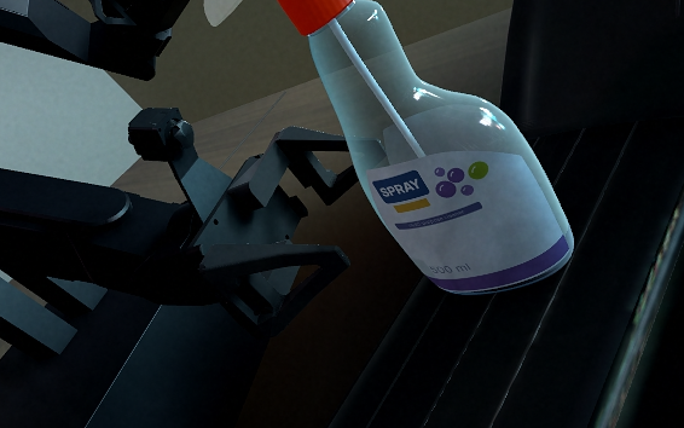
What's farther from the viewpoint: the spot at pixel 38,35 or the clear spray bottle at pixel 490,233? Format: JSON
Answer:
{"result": "spot at pixel 38,35"}
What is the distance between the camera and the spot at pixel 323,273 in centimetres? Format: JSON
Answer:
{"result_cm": 27}
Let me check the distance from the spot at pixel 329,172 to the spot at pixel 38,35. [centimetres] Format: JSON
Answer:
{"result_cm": 74}
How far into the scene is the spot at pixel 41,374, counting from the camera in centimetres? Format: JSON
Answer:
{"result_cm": 84}
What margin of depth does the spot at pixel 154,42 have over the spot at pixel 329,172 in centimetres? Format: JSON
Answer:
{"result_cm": 50}
